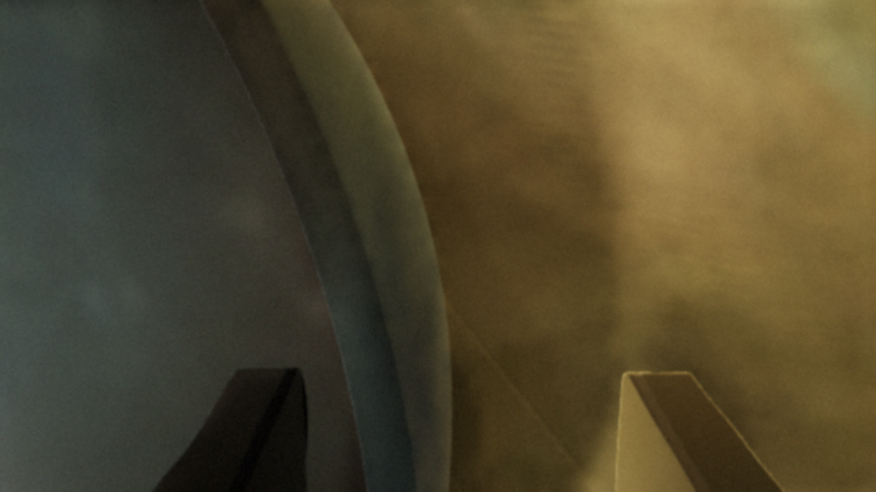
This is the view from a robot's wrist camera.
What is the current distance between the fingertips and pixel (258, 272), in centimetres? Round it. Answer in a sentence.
From the end effector fingertips to pixel (258, 272) it is 5 centimetres.
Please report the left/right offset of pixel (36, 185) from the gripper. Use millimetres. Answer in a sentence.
The side offset from the fingertips to pixel (36, 185) works out to 76 millimetres to the left.
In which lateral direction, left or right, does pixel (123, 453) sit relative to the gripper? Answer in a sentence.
Relative to the end effector, pixel (123, 453) falls on the left.
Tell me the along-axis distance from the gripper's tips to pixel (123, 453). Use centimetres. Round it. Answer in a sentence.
The remaining forward travel before the fingers are even with pixel (123, 453) is 5 centimetres.
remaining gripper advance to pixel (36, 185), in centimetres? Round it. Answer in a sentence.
Only counting the approach direction, pixel (36, 185) is forward of the fingertip plane by 6 centimetres.
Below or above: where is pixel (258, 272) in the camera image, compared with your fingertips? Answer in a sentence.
In the camera image, pixel (258, 272) is above the fingertips.
